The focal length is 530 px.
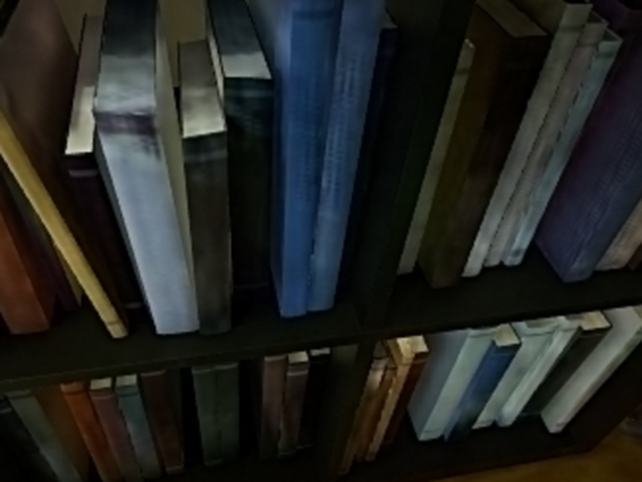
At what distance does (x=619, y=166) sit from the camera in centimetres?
42.1

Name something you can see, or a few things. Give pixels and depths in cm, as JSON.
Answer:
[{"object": "books", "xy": [577, 352], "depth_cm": 66.7}]

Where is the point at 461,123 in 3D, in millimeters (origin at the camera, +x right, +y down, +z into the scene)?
(100, -88, 388)

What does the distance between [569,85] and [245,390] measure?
23.26 inches

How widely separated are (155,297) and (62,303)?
0.311 ft

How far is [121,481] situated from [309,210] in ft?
1.665

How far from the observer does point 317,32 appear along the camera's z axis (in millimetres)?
267

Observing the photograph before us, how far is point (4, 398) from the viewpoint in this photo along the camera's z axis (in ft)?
1.602

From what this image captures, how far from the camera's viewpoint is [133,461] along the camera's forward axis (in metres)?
0.640

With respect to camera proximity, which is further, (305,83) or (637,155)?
(637,155)

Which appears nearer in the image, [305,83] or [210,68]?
[305,83]

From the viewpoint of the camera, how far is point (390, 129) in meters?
0.333

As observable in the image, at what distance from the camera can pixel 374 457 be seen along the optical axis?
2.417 ft

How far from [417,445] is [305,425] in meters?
0.178

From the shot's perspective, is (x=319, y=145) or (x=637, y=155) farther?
(x=637, y=155)

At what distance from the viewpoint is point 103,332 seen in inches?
16.74

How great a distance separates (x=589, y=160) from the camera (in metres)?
0.448

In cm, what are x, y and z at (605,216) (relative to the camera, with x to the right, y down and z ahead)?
(22.4, -2.4, 44.7)
